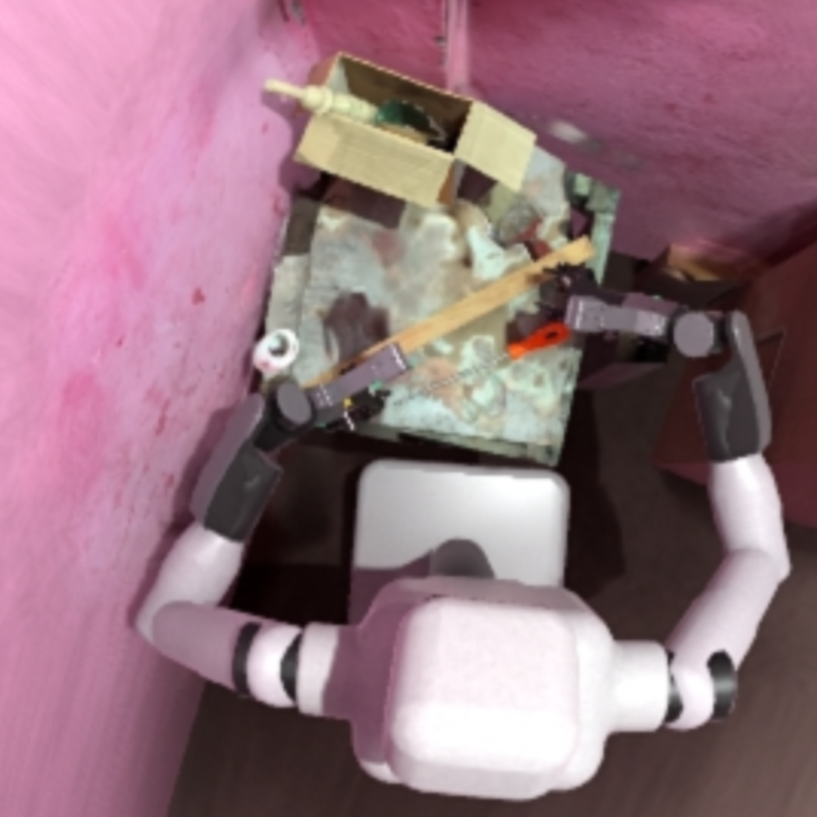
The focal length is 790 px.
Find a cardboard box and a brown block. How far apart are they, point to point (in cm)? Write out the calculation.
Cardboard box: at (330, 144), depth ≈ 110.1 cm
Brown block: at (672, 281), depth ≈ 179.2 cm
Gap in the image plane ≈ 72.5 cm
Depth gap = 179.2 − 110.1 = 69.1 cm
Straight-line distance = √(gap in the image plane² + depth gap²) = √(72.5² + 69.1²) = 100.2 cm
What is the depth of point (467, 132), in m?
1.10
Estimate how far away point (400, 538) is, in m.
1.70
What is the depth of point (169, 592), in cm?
95.3
